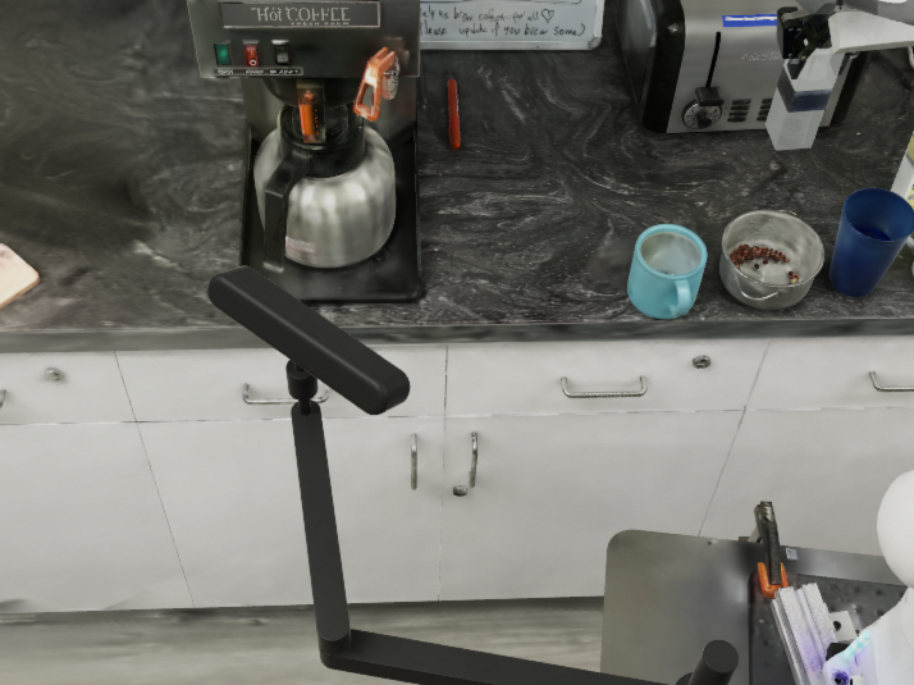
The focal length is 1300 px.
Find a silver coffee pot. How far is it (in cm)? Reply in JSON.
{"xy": [328, 197], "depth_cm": 146.4}
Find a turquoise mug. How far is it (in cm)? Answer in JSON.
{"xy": [666, 257], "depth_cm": 155.0}
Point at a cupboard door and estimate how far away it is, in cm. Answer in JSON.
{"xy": [19, 528], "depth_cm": 187.3}
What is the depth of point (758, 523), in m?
1.489
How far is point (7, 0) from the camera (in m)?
1.827
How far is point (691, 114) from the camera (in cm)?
167.2
